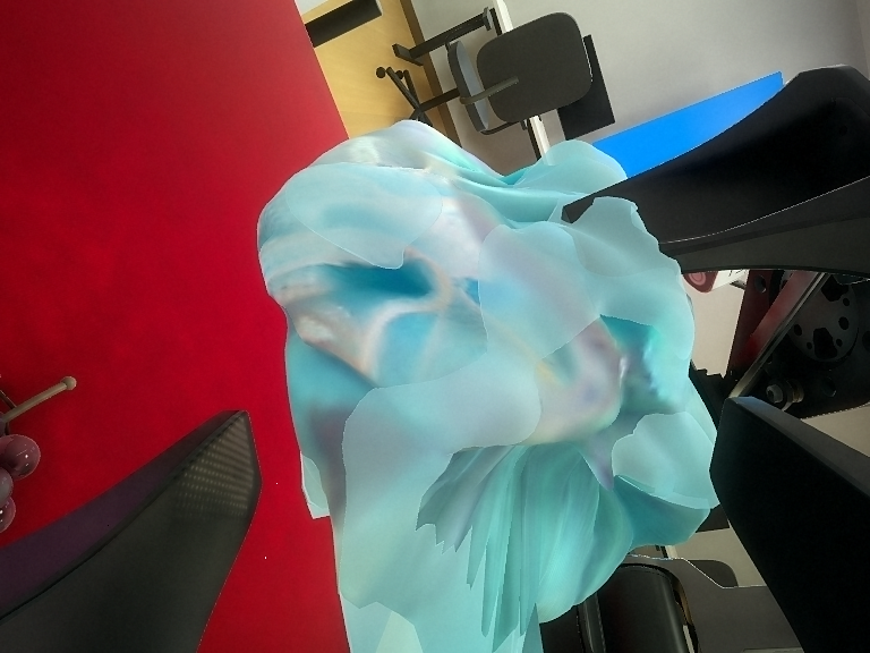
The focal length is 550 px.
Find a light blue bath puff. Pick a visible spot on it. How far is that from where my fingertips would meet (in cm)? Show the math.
Where the fingertips would meet: pixel (481, 436), depth ≈ 12.0 cm
Light blue bath puff: pixel (453, 324), depth ≈ 11.6 cm
Forward = object depth - fingertip depth = 11.6 - 12.0 = -0.4 cm
Right of the fingertips ≈ -0.6 cm
Down from the fingertips ≈ -2.5 cm
Total distance = sqrt(forward^2 + right^2 + down^2) = sqrt((-0.4)^2 + (-0.6)^2 + (-2.5)^2) = 2.6 cm
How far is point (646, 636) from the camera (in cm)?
37.6
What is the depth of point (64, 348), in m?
0.257
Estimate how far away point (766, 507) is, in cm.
10.0
